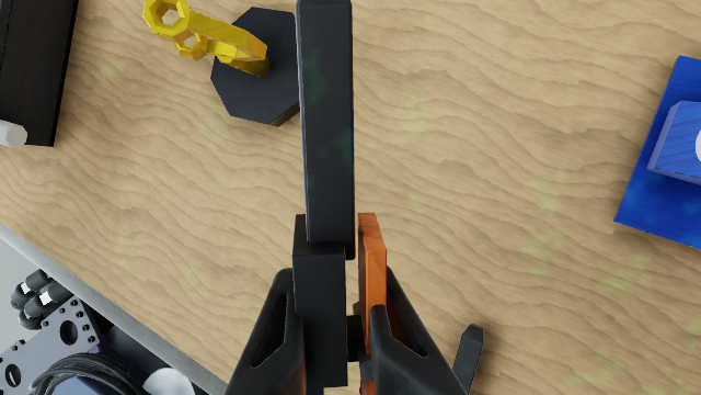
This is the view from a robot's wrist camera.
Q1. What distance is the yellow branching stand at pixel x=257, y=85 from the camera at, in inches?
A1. approximately 8.1 inches

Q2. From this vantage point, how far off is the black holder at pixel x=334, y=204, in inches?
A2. approximately 3.1 inches

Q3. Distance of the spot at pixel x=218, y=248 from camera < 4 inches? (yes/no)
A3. no

